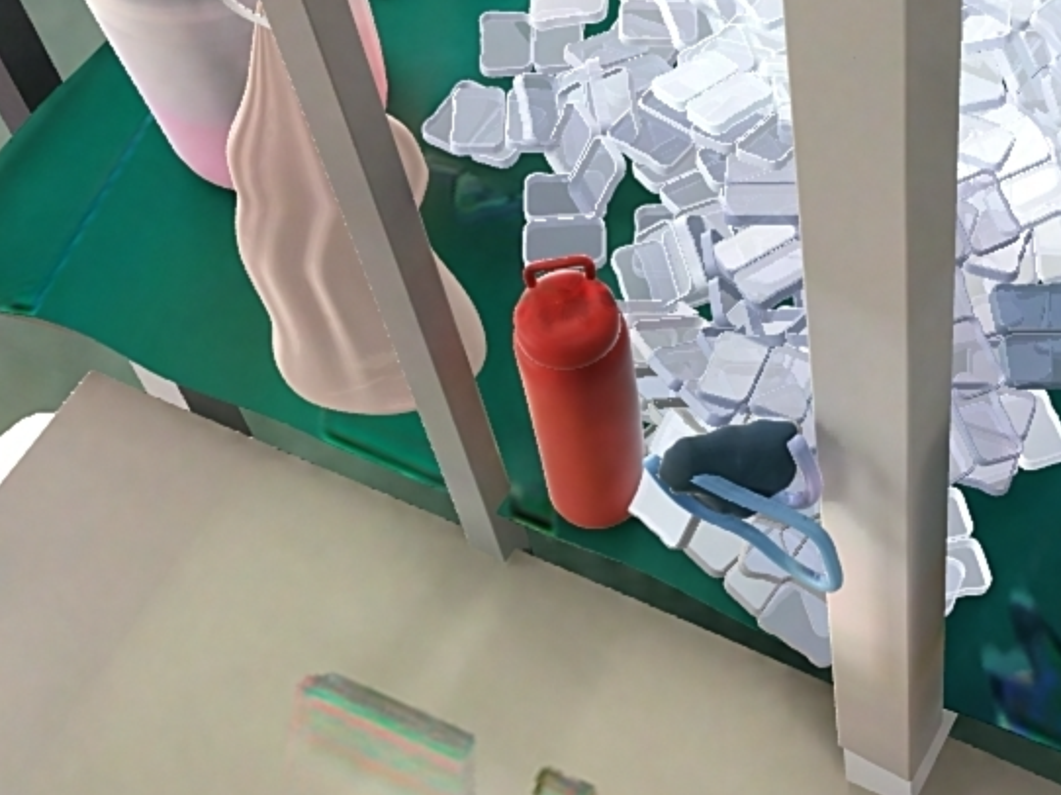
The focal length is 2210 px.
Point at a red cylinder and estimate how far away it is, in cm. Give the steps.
Pixel: (580, 390)
Endpoints: (526, 401), (638, 384)
Size in the image = √((638 − 526)² + (401 − 384)²) = 113 px
Actual size ≈ 6.8 cm
Distance from the camera = focal length × actual size / size in the image = 2210 × 6.8 / 113 = 133.0 cm
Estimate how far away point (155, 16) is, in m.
1.397
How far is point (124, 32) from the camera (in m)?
1.428
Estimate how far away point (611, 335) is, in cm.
128.5
